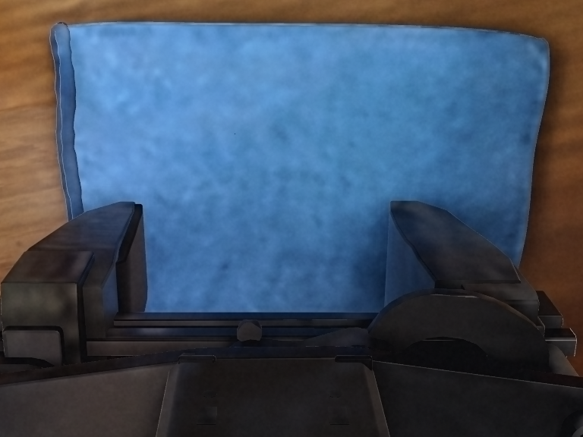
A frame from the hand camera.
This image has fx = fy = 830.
Seen from the camera, which is farther off, pixel [74, 248] or pixel [251, 66]? Seen from the camera, of pixel [74, 248] and pixel [251, 66] the further one is pixel [251, 66].
Estimate depth: pixel [133, 343]. The camera sees pixel [133, 343] at a depth of 13 cm.
depth from camera for pixel [291, 198] The range from the camera to pixel [291, 198] is 18 cm.
